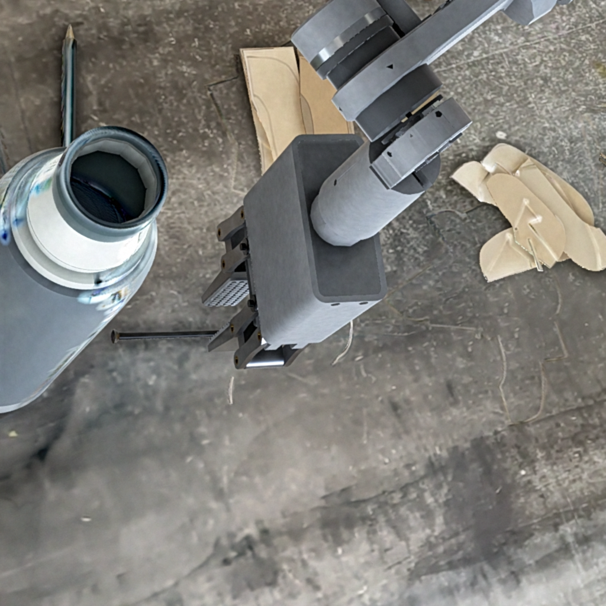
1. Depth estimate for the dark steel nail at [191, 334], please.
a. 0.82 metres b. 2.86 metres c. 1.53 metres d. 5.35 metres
c
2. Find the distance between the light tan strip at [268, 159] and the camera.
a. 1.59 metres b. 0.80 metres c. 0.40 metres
a
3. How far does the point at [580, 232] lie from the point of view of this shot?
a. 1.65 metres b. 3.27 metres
a
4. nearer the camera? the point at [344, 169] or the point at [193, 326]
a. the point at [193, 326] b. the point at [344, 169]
b
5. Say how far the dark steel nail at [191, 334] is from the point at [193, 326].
0.01 metres
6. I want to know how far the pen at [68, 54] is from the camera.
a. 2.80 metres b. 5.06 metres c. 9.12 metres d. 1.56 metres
d
